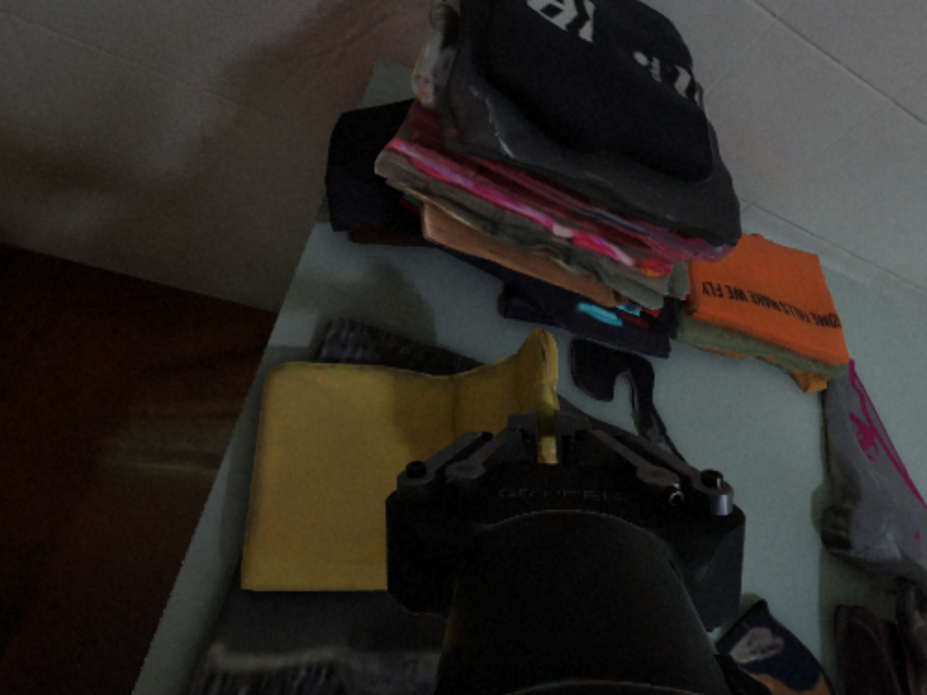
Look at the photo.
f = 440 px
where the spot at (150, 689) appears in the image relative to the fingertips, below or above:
below
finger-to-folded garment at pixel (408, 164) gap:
208mm
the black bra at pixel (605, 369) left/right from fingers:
71mm right
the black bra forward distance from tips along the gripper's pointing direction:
221mm
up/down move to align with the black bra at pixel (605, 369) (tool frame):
25mm down
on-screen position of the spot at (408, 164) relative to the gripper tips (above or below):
above
